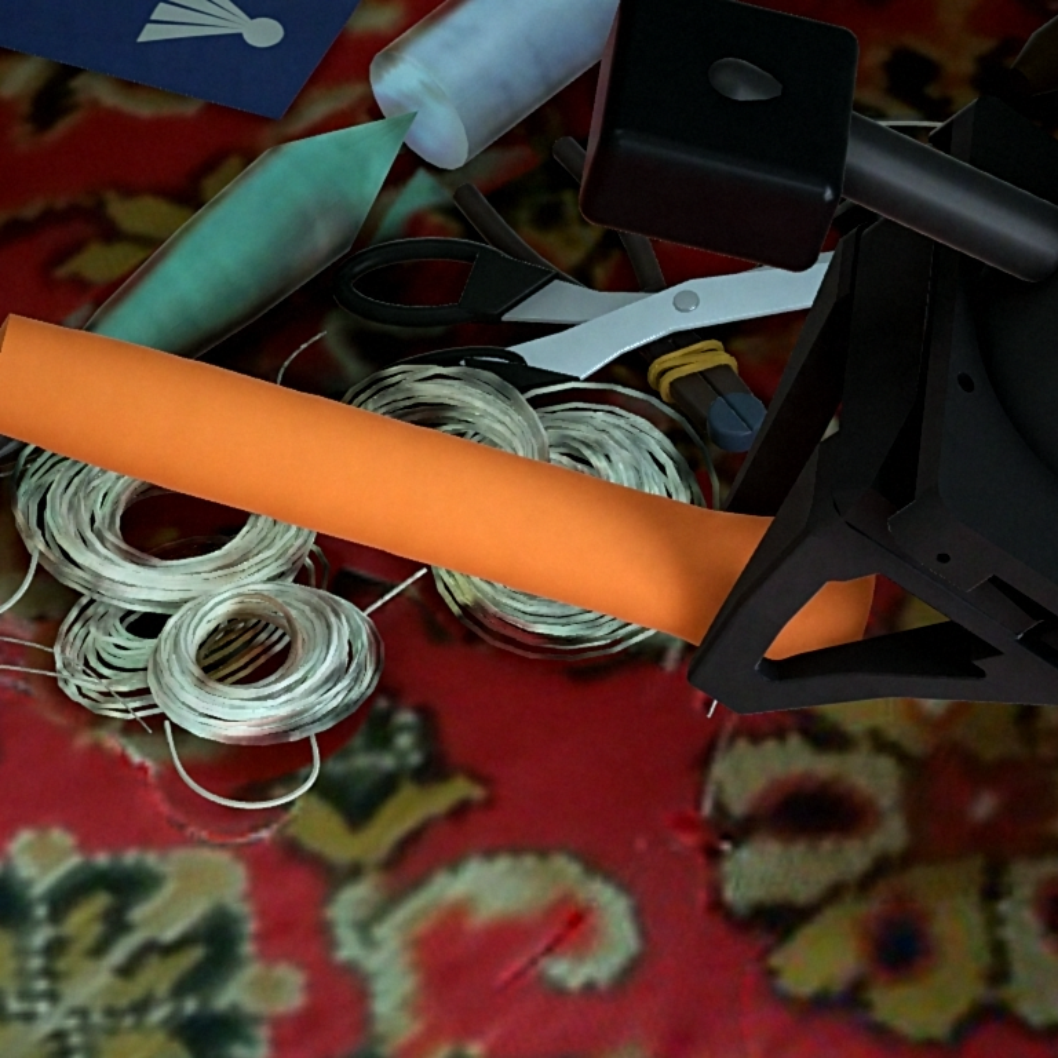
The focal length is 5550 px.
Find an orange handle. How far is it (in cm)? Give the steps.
Pixel: (226, 431)
Opposite edges: (354, 542), (388, 417)
Apparent size = sqrt((388 - 354)**2 + (542 - 417)**2) = 130 px
Real size ~ 2.4 cm
Distance from the camera = focal length * real size / apparent size = 5550 * 2.4 / 130 = 102.5 cm
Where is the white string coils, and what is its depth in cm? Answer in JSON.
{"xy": [171, 661], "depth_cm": 113.9}
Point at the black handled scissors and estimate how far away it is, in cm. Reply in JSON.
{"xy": [637, 324], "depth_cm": 120.8}
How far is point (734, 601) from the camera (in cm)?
100.5
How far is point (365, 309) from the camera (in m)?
1.22
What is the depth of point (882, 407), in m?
0.97
